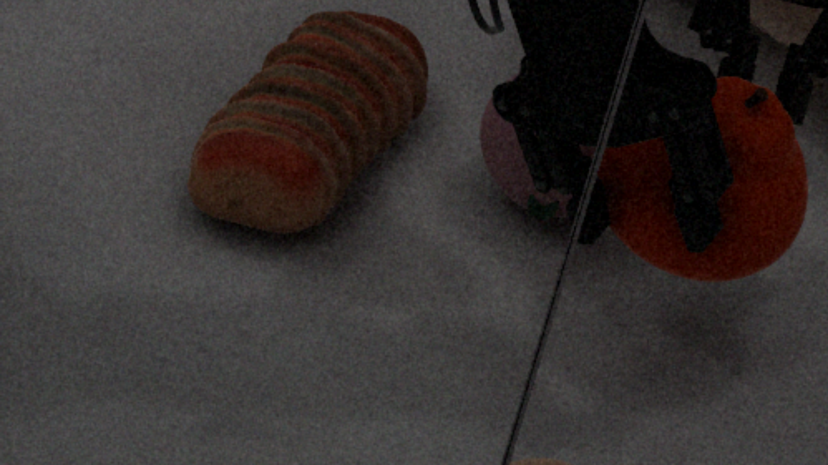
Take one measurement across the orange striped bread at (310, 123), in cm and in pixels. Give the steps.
Actual size: about 6.2 cm
Edge pixels: (257, 74), (360, 170)
Apparent size = sqrt((360 - 257)^2 + (170 - 74)^2) = 141 px
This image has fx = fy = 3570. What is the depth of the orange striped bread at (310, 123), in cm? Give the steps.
Distance = focal length * actual size / apparent size = 3570 * 6.2 / 141 = 157.0 cm
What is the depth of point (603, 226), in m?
1.427
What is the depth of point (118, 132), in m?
1.504
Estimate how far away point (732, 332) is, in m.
1.489
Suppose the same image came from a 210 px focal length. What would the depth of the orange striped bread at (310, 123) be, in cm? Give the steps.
Distance = focal length * actual size / apparent size = 210 * 6.2 / 141 = 9.2 cm
